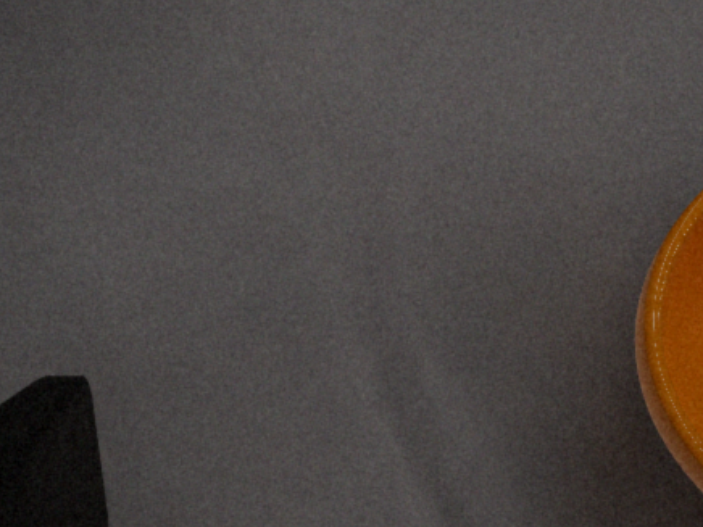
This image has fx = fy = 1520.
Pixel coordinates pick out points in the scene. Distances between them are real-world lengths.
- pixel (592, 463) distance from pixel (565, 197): 45 mm
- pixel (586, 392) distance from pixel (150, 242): 74 mm
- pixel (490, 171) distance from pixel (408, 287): 25 mm
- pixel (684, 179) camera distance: 255 mm
